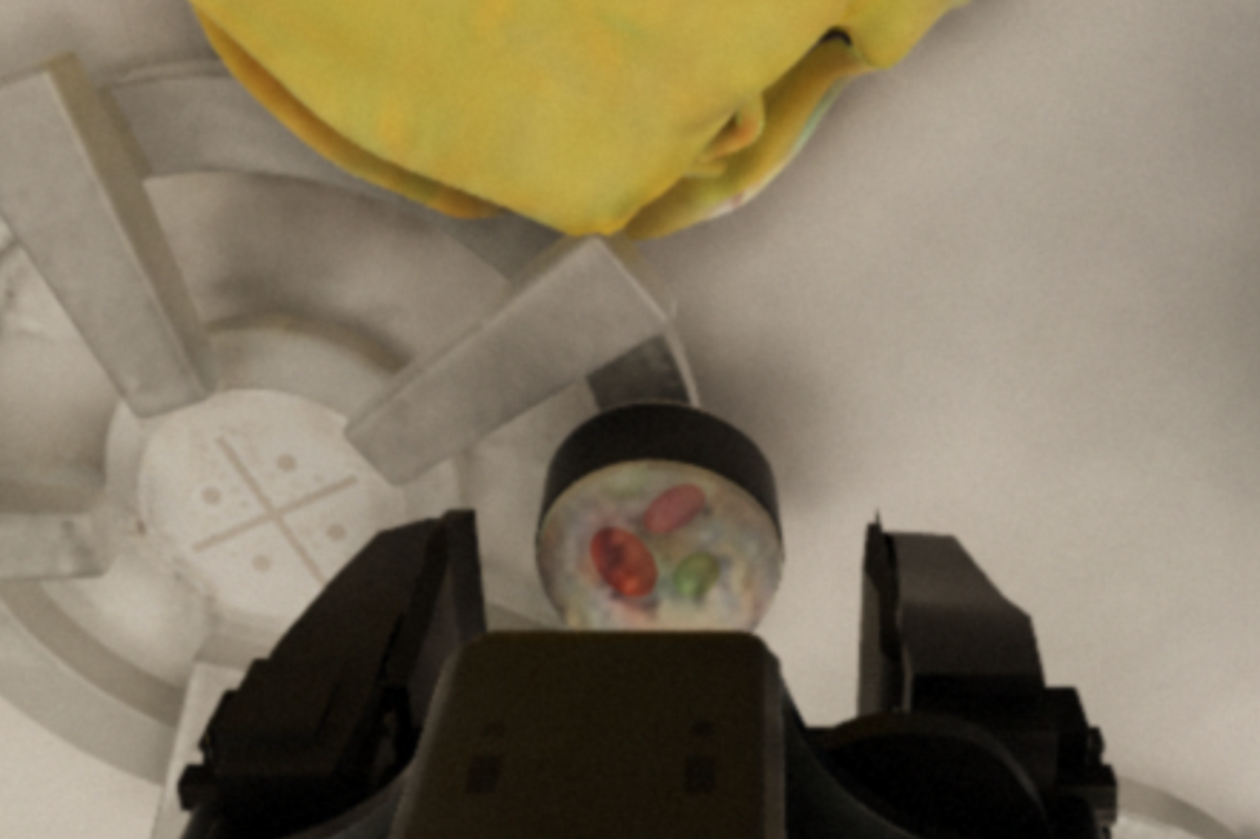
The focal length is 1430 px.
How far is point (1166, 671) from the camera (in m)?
0.244
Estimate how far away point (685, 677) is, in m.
0.115
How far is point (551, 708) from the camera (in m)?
0.111
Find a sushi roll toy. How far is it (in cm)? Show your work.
Location: (622, 522)
Edge pixels: (538, 513), (778, 517)
Apparent size = sqrt((778 - 538)^2 + (517 - 513)^2) = 240 px
Real size ≈ 3.2 cm
Depth = focal length * real size / apparent size = 1430 * 3.2 / 240 = 19.1 cm
